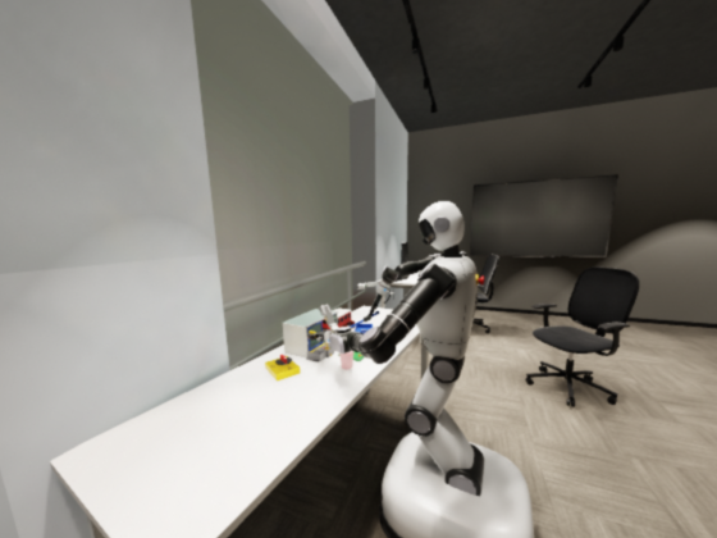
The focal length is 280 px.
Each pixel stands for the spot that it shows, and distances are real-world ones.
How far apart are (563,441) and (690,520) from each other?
1.808 feet

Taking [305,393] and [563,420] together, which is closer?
[305,393]

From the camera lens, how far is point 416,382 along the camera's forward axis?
2.433 metres

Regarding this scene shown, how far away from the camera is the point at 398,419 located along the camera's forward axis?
6.360 ft

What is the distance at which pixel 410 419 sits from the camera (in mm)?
1166

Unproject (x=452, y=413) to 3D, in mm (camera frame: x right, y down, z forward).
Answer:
(717, 1138, 1997)

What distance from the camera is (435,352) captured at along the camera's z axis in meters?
1.093

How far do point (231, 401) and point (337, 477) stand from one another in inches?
36.16

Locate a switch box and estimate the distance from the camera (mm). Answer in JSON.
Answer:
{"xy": [283, 364], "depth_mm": 1183}

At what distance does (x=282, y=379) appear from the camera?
3.710ft

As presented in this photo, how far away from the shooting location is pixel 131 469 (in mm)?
696

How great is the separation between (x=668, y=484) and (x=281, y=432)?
2.087m

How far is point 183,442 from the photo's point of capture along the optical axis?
787 millimetres

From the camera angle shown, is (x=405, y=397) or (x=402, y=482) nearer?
(x=402, y=482)

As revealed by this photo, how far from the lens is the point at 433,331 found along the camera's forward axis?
3.469 ft

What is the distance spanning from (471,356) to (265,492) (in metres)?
2.757

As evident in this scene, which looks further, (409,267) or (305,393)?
(409,267)

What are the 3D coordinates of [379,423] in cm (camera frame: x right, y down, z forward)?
(15.9, 115.9, 190.2)
